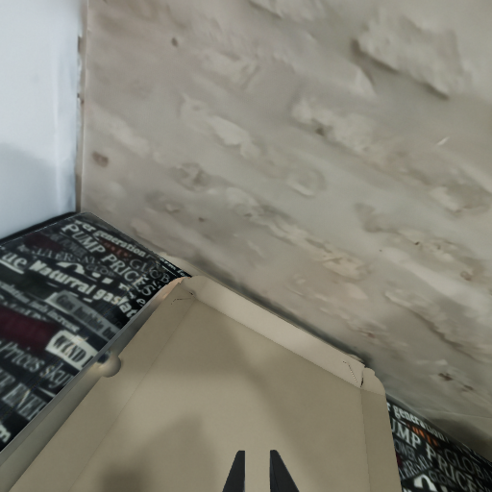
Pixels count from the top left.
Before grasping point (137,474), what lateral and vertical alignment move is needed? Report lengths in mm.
left by 117 millimeters and down by 162 millimeters

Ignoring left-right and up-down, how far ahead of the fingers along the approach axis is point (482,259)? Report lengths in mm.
approximately 249 millimeters

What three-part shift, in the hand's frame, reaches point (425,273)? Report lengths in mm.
right by 265 millimeters, up by 17 millimeters and forward by 282 millimeters

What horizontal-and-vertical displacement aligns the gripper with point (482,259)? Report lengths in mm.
right by 319 millimeters and up by 43 millimeters

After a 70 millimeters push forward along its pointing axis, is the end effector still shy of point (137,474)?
yes

